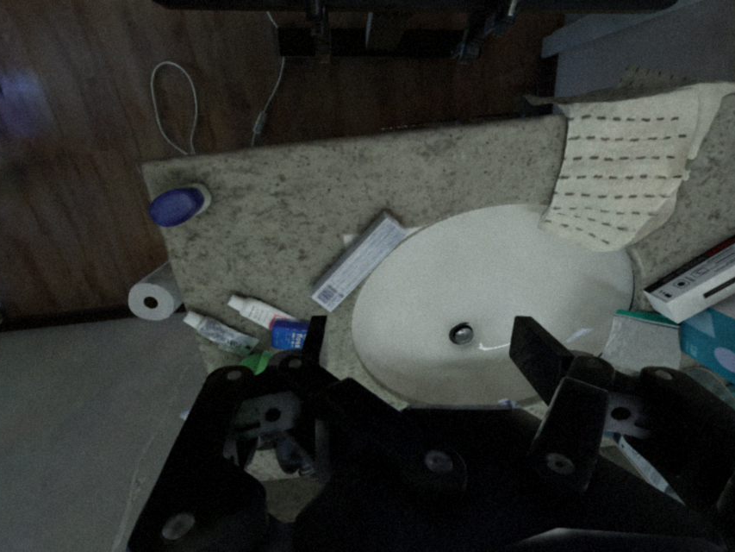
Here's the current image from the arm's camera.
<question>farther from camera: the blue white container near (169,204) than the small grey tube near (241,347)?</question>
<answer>no</answer>
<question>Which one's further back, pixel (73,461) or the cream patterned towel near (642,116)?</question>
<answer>Pixel (73,461) is farther.</answer>
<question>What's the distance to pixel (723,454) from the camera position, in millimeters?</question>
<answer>The depth is 87 mm.</answer>
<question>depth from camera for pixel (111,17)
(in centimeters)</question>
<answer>Somewhere near 101.8 cm.</answer>
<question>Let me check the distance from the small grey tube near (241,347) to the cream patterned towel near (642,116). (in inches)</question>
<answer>It's about 22.8 in.</answer>
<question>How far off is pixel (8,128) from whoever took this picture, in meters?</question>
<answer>About 1.116 m from the camera.</answer>
